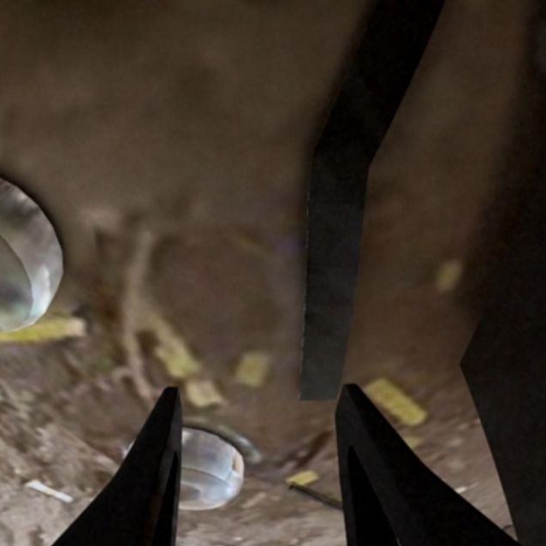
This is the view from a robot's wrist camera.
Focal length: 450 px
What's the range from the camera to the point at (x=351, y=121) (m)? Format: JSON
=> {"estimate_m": 0.142}
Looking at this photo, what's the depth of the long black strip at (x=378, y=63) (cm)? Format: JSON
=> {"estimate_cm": 13.0}
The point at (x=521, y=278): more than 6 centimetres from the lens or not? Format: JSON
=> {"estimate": true}
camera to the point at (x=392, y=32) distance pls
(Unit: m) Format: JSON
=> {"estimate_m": 0.124}
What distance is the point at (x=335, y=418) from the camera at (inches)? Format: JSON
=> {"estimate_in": 4.4}
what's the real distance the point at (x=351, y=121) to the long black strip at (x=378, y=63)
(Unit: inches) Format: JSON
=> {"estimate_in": 0.9}
